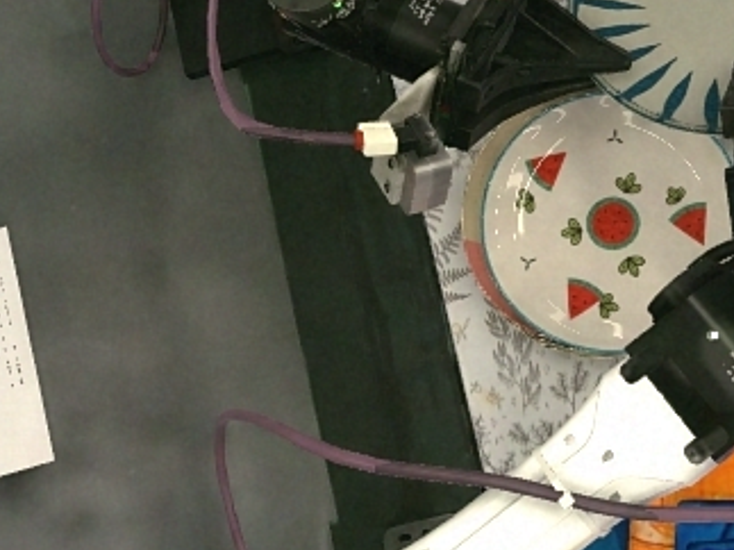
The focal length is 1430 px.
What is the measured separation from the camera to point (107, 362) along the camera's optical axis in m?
1.239

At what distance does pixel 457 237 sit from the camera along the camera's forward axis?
117.9cm

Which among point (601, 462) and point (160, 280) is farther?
point (160, 280)

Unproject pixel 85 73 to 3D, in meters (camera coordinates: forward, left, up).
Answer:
(1.291, 0.248, 0.178)

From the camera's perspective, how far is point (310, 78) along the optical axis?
4.057 ft

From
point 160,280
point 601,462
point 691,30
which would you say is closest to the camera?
point 601,462

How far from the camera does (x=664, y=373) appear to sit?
2.124ft

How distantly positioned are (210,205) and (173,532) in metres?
0.275

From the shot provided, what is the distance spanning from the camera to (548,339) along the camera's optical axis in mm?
1120

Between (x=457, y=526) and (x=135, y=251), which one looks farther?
(x=135, y=251)

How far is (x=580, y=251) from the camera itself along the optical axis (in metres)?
1.110

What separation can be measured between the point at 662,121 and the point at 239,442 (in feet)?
1.662

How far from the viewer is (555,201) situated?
1.119m

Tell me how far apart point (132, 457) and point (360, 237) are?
26.3cm

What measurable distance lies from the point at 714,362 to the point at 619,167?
1.597ft

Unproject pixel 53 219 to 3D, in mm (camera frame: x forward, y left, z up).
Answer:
(1274, 271, 49)

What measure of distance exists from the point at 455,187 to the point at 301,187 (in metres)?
0.133

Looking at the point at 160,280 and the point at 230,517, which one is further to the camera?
the point at 160,280

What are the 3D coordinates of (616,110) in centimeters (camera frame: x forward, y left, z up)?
(111.0, -19.6, 12.9)

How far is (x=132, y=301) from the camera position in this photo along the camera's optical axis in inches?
48.96

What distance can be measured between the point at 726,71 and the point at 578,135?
25.7 centimetres

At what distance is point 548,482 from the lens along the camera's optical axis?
65.5cm

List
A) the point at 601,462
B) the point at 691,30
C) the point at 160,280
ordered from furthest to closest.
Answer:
the point at 160,280
the point at 691,30
the point at 601,462
